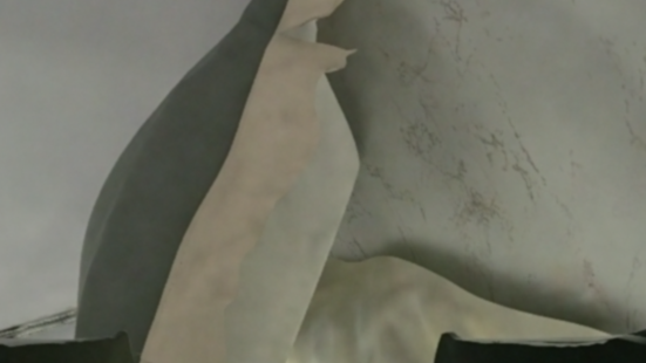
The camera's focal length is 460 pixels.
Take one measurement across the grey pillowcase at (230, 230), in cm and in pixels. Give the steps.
Actual span ≈ 15.3 cm
Opposite edges: (105, 181), (323, 266)
Span in the image = √((323 - 105)² + (266 - 181)²) = 234 px
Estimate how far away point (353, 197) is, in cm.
43.1
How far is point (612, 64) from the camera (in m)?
0.145
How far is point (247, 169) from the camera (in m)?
0.209
